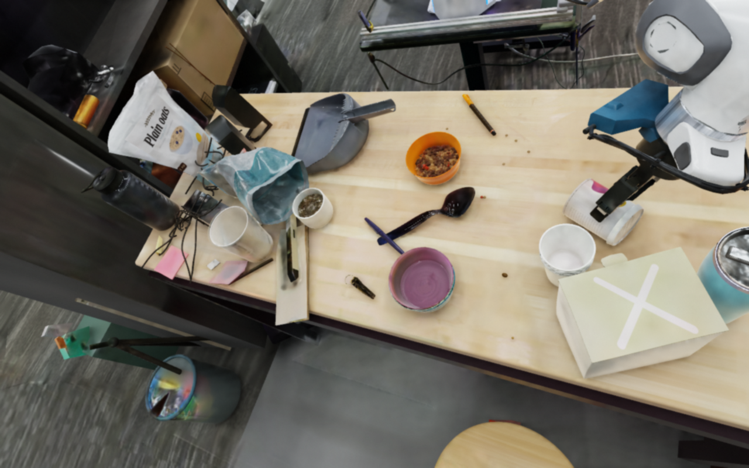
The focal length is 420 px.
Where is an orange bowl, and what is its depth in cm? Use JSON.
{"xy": [440, 140], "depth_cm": 91.5}
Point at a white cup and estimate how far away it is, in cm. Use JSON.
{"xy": [229, 232], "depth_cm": 96.2}
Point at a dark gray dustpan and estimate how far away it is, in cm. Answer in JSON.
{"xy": [322, 145], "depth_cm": 106.5}
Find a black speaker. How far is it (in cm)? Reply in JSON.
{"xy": [230, 136], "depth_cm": 100.3}
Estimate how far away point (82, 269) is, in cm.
122.9
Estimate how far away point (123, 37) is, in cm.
149.0
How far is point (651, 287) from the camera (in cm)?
53.0
